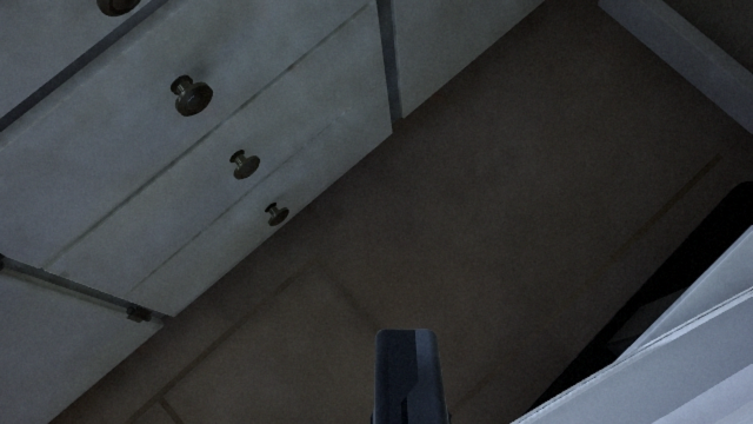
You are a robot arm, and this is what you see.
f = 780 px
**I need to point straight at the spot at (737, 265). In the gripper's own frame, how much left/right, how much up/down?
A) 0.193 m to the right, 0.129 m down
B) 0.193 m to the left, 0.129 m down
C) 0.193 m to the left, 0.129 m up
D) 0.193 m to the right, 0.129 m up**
A

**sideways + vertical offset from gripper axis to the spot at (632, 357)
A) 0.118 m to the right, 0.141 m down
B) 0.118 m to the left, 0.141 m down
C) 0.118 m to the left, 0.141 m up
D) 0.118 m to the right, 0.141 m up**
A

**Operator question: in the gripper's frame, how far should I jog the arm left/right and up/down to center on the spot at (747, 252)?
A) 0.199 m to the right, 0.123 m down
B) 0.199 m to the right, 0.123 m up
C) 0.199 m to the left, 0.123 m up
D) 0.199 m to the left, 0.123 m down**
A

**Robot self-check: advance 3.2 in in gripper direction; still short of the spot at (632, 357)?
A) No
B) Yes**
B

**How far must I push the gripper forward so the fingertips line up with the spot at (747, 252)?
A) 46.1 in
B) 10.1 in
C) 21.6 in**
B

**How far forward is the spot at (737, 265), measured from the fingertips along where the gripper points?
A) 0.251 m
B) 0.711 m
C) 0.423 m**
A

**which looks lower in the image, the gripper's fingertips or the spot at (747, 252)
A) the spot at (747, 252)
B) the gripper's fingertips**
B

